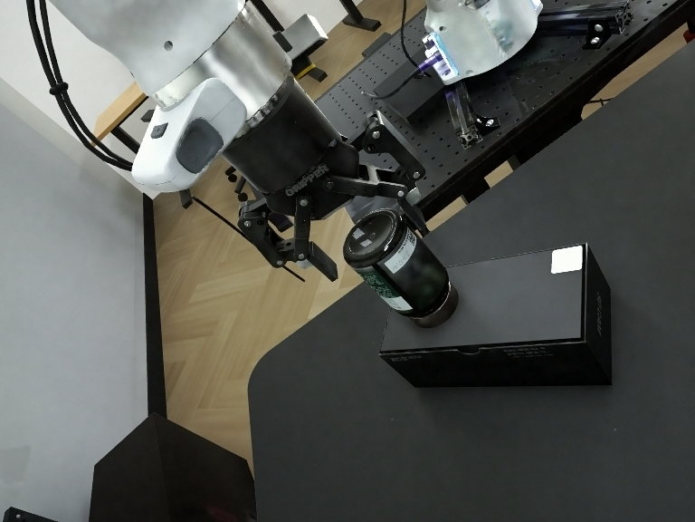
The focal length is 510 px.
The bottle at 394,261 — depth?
42.6 cm
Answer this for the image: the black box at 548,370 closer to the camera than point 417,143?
yep
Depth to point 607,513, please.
38.5 cm
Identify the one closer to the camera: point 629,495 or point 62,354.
point 629,495
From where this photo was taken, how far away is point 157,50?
29.1 cm
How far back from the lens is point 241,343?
217.4 cm
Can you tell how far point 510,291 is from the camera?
46.4 cm
